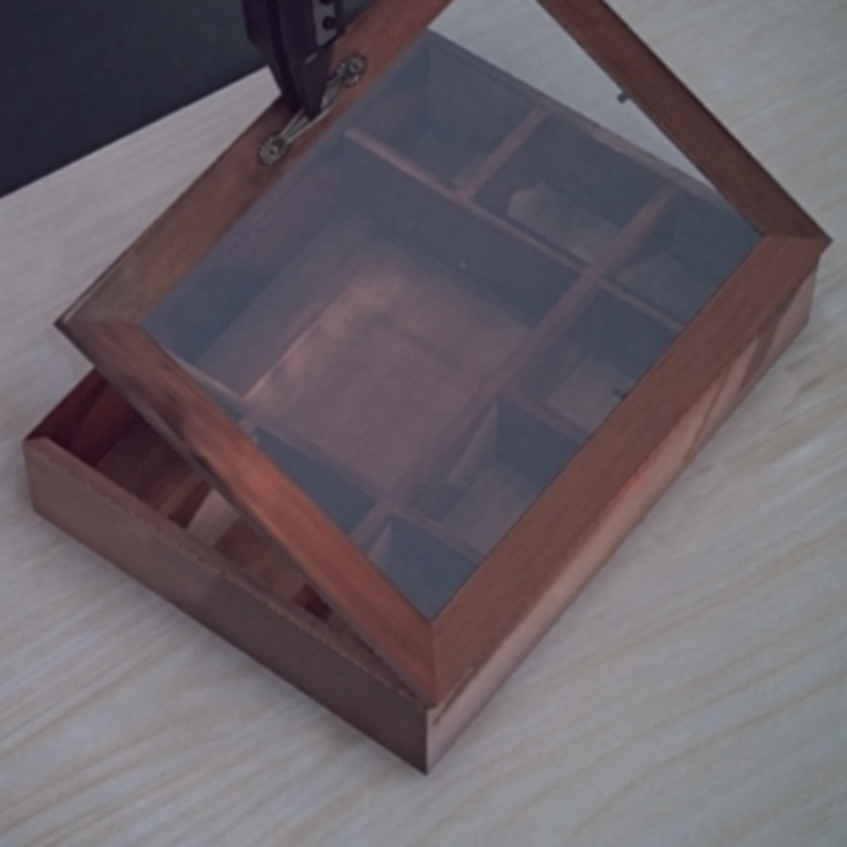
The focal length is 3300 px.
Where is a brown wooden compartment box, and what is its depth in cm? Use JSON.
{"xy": [436, 410], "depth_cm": 121.2}
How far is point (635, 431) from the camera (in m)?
1.234
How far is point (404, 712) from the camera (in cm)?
119.9
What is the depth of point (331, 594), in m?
1.174
